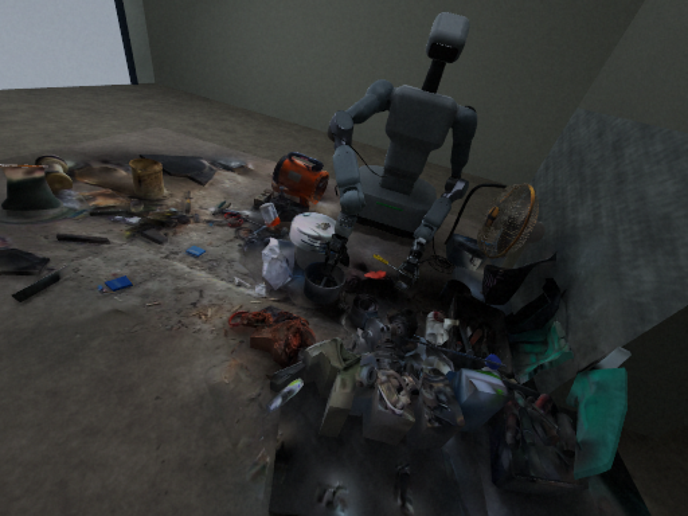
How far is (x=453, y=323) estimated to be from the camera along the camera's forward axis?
3.507 ft

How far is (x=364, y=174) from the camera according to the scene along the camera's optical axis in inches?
72.44

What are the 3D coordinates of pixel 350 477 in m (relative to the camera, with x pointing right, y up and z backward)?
(0.015, -0.561, -0.718)

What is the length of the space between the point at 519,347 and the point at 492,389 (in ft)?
1.451

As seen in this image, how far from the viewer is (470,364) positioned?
3.457 feet

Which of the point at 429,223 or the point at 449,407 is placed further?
the point at 429,223

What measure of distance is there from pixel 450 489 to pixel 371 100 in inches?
56.75

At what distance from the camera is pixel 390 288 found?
4.464 feet

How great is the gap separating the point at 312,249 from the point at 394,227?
638 millimetres

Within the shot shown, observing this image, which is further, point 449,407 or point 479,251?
point 479,251

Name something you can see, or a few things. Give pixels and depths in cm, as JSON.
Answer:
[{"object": "turquoise panel", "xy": [599, 413], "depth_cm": 77.4}]

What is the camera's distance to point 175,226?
1398mm

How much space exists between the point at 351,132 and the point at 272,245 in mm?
606

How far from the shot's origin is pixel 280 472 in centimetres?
69.5

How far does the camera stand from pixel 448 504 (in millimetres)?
716

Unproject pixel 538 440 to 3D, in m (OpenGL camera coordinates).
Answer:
(0.567, -0.532, -0.821)

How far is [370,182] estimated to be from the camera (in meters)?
1.733
